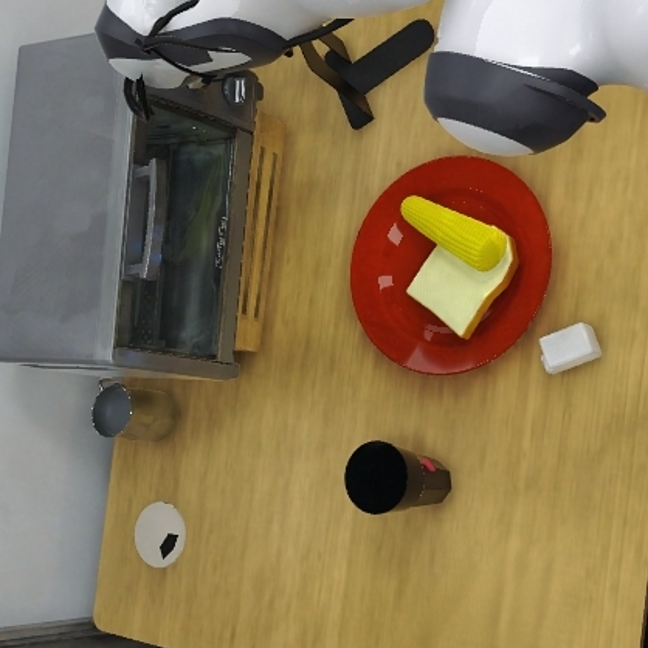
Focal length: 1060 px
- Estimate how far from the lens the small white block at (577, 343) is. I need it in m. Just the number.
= 1.11
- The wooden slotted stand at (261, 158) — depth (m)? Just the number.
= 1.37
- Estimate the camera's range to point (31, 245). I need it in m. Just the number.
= 1.27
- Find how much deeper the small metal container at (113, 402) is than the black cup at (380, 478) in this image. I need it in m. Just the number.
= 0.25
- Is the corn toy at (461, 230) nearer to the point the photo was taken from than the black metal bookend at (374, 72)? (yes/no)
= Yes
